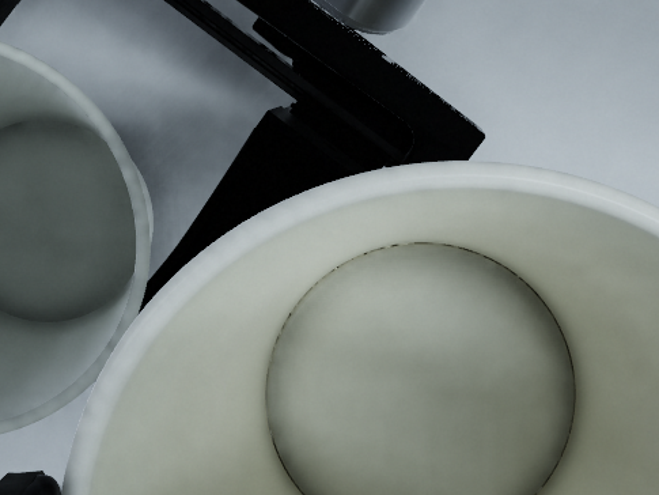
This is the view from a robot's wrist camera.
Under 10 centimetres from the camera, the point at (651, 320)? True or false?
=> false
Range to the point at (86, 182)? Report lengths in cm. Use a full sentence.
=> The point at (86, 182) lies at roughly 28.0 centimetres from the camera.
depth check: the point at (381, 68) vs the point at (522, 268), which is farther
Use a full sentence.
=> Of the point at (381, 68) and the point at (522, 268), the more remote from the camera is the point at (381, 68).
Checking: how far is the point at (114, 259) from my camera right now? Report lengths in cm. Use a full sentence.
=> The point at (114, 259) sits 28.1 centimetres from the camera.
If I'm looking through this camera, how far away is the point at (65, 222)? Report lengths in cm. Use a full sentence.
=> The point at (65, 222) lies at roughly 28.0 centimetres from the camera.
What's the distance to the point at (363, 177) from the camera position? Report lengths in cm. Use a full sentence.
=> The camera depth at the point at (363, 177) is 10.0 centimetres.
Find the real distance, not the image one, between the point at (363, 177) and the point at (65, 222). Report lengths in cm. Use a full sentence.
=> Measured point to point, the point at (363, 177) and the point at (65, 222) are 19.4 centimetres apart.
